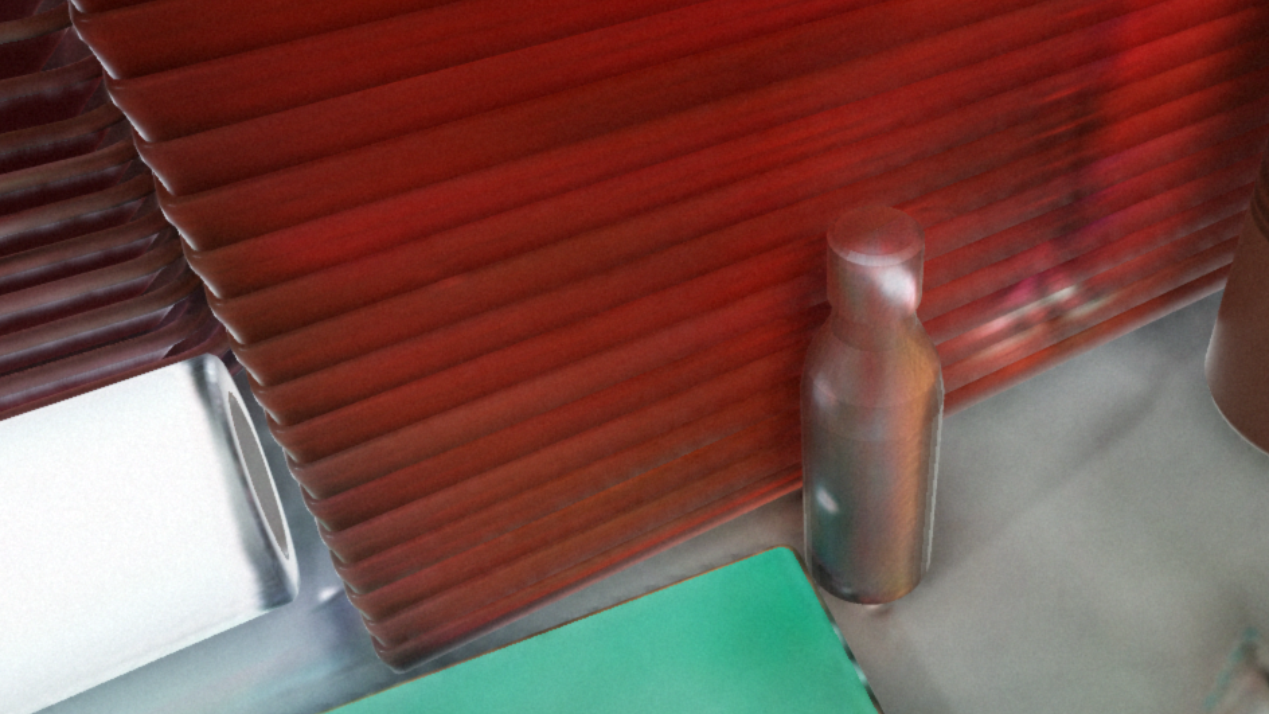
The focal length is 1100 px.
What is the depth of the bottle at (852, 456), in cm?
25.7
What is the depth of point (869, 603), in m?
0.276
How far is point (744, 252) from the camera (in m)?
0.239
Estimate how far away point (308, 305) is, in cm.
19.2
